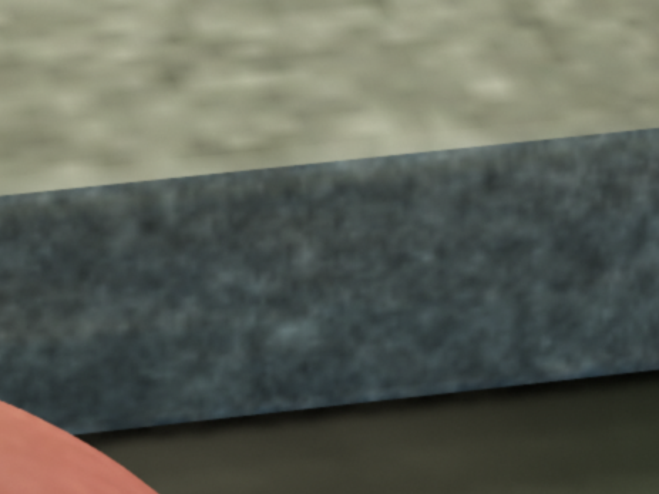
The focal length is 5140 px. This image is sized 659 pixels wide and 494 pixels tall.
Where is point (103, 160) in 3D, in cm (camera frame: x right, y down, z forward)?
(-2.3, -0.9, 52.6)

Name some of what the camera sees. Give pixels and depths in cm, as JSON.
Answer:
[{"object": "grey block", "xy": [151, 204], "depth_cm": 52.5}]

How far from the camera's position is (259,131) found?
1.743 feet

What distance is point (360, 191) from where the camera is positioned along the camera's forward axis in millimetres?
529

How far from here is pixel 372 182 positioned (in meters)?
0.529

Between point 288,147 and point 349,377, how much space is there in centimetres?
2.7

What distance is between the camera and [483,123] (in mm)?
533

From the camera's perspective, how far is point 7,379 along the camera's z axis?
1.742 feet

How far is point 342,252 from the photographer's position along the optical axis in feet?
1.746

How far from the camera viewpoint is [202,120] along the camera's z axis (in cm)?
53.4

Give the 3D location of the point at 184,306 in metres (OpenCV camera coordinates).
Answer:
(-0.015, 0.006, 0.531)

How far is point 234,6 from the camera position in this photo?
0.557 m
